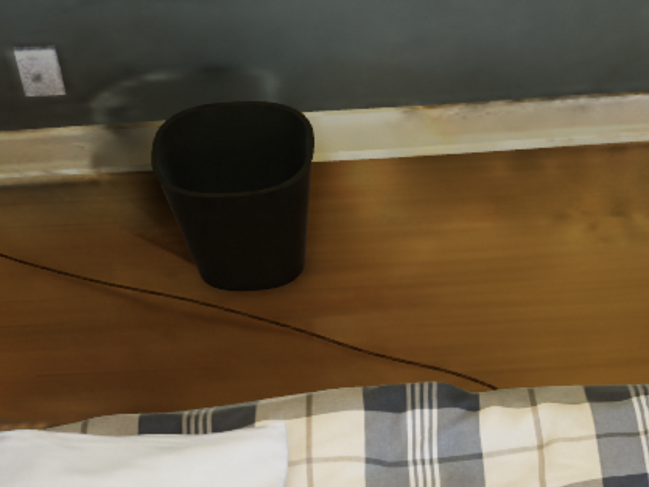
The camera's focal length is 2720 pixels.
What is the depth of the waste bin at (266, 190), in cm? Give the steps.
Physical size ~ 32.7 cm
Opposite edges: (232, 101), (232, 290)
Apparent size = 290 - 101 = 189 px
Depth = focal length * physical size / apparent size = 2720 * 32.7 / 189 = 470.6 cm
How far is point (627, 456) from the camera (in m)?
3.575
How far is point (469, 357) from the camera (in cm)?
455.8
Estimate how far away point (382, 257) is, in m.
4.708
